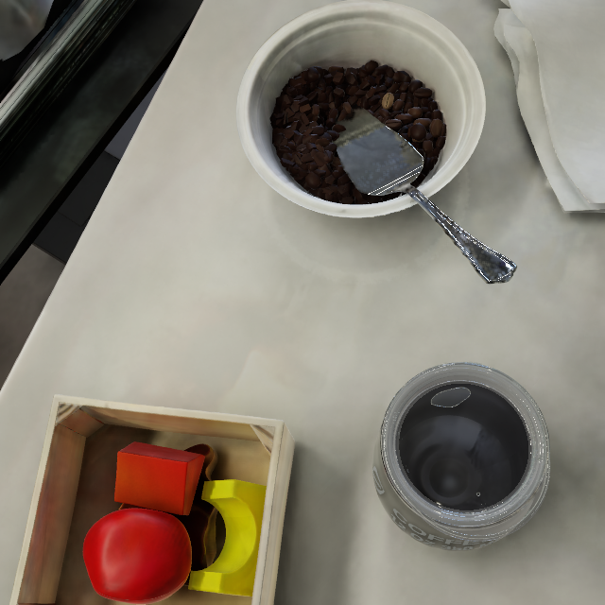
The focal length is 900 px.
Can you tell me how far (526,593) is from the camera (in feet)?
1.684

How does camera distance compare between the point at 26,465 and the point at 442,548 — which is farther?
the point at 26,465

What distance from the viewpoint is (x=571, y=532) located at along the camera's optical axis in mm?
522

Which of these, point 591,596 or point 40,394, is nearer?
point 591,596

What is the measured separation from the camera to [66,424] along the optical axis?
51.6 cm

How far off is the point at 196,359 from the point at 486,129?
0.250m

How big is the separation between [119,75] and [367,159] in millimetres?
290

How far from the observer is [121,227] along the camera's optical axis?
2.011ft

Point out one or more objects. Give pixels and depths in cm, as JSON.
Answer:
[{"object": "red block", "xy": [179, 473], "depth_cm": 49.9}, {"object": "silver cake server", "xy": [360, 157], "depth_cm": 58.3}, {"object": "white bowl", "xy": [343, 25], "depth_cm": 59.4}, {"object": "red toy tomato", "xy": [140, 564], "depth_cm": 47.6}, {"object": "coffee tumbler", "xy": [447, 441], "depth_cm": 43.7}, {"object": "black tumbler", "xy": [438, 538], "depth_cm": 45.4}]

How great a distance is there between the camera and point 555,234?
58.4 centimetres

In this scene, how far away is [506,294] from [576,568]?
0.170 meters

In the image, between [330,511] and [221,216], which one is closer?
[330,511]

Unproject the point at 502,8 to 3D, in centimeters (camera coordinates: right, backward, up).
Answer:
(14.3, -64.5, 21.1)

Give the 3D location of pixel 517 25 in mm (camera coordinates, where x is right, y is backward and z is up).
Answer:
(150, -629, 193)

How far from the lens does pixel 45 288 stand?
1.549 metres

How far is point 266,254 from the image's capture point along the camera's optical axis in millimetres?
597

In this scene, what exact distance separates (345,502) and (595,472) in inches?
5.84

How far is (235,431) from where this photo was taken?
52.8 centimetres
